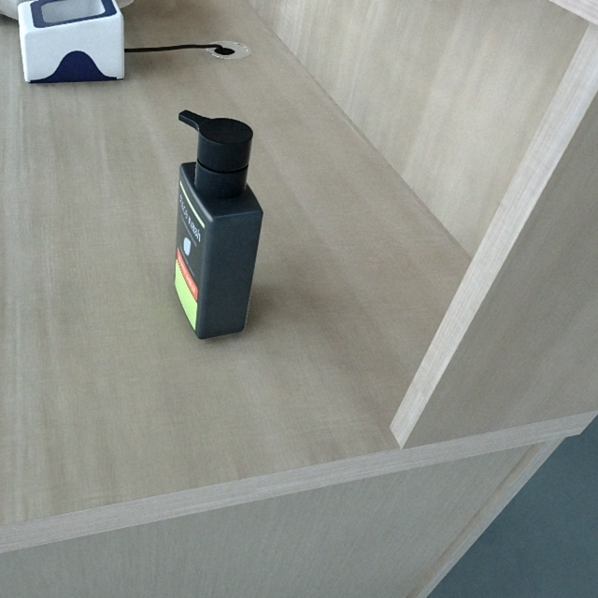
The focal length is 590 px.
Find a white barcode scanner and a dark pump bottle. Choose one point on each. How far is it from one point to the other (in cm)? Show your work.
White barcode scanner: at (77, 25), depth: about 62.4 cm
Dark pump bottle: at (221, 291), depth: about 36.6 cm
Offset in the image plane: about 32.0 cm
Depth offset = 62.4 - 36.6 = 25.8 cm
Straight-line distance = sqrt(offset in the image plane^2 + depth offset^2) = sqrt(32.0^2 + 25.8^2) = 41.1 cm
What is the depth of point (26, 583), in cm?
39.1
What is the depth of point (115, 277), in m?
0.435
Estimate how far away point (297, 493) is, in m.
0.399
